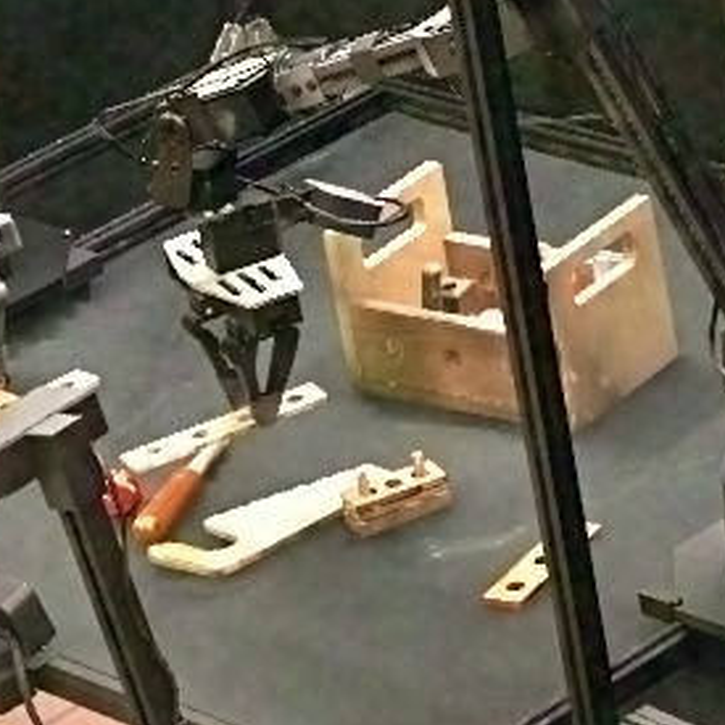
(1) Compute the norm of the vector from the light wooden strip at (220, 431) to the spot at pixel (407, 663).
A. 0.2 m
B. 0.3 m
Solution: B.
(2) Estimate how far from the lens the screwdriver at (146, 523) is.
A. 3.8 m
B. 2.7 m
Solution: A.
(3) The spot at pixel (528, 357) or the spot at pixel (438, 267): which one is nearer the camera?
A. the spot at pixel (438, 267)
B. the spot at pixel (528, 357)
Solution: B.
